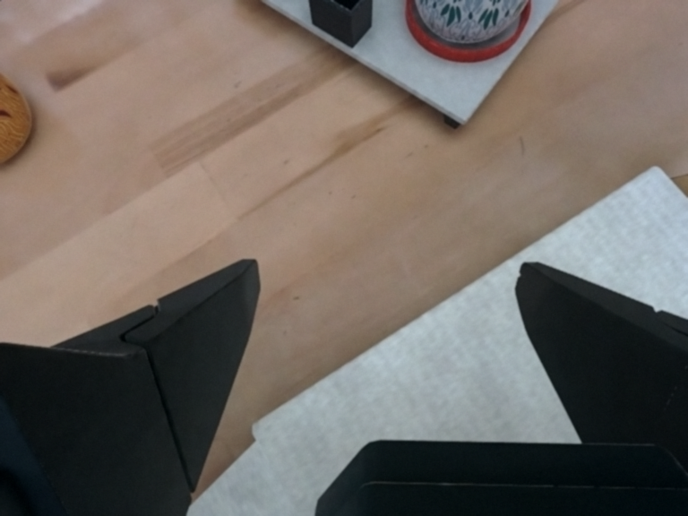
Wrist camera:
Distance of pixel 176,437 from the lens?
6.9cm.

Distance of pixel 163,4 from the lens?
25.5cm.

Distance of pixel 263,107 from the lens?
23.4cm.

Distance of pixel 632,165 from the lens?
21.5cm.

Distance of pixel 115,70 from the lens?
24.5cm.

Distance of pixel 75,339 from the lens?
6.1cm.

how far is pixel 176,437 from pixel 115,70 in real life
26.0cm.

Estimate the real-world distance between pixel 75,339 and pixel 163,4.
27.7cm.

